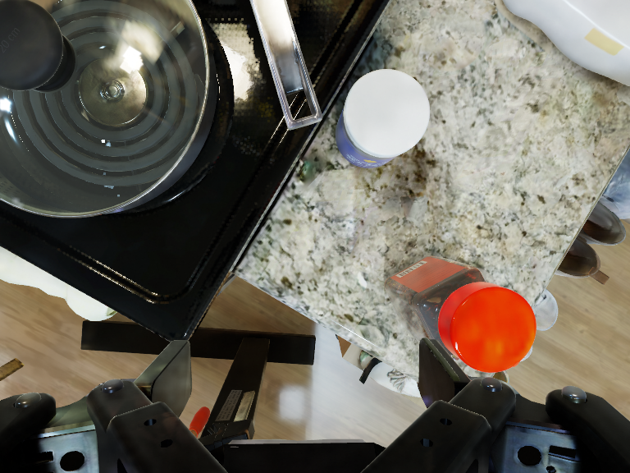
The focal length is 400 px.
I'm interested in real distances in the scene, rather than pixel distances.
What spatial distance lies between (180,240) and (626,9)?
1.393 ft

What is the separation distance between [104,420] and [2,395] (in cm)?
151.4

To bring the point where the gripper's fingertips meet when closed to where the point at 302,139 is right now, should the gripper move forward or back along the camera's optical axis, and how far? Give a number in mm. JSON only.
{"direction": "forward", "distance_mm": 161}

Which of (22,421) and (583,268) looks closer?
(22,421)

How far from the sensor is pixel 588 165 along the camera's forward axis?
0.400m

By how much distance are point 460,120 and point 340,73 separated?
0.463 feet

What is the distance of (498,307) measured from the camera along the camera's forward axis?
0.250 meters

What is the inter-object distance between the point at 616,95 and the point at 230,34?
378 mm

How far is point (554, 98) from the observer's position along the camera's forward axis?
0.395 m

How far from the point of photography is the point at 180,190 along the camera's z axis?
324mm

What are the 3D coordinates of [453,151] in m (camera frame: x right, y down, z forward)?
(0.136, -0.084, 0.393)

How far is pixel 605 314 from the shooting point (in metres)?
1.298

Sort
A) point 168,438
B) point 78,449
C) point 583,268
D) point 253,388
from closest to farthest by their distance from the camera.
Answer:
point 168,438, point 78,449, point 583,268, point 253,388

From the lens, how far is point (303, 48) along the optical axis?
1.070ft

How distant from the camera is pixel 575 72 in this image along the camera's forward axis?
0.395 meters

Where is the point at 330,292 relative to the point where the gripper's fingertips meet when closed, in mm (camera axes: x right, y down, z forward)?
(18, 9, 230)

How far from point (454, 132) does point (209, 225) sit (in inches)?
9.89

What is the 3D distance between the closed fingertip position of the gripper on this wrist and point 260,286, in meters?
0.236

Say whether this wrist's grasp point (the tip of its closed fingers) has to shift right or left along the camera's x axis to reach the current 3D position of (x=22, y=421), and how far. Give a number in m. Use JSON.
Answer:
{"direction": "left", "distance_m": 0.063}

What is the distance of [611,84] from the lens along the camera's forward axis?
39.7cm

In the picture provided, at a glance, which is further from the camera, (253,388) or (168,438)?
(253,388)

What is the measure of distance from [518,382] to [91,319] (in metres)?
1.315

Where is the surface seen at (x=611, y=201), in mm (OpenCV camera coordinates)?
(491, -58, 660)

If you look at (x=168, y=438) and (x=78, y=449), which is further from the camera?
(x=78, y=449)

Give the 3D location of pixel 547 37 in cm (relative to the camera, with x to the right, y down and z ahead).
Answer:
(22.9, -19.6, 39.2)

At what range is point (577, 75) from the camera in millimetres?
395

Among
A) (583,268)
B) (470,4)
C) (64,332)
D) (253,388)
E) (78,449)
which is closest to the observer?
(78,449)
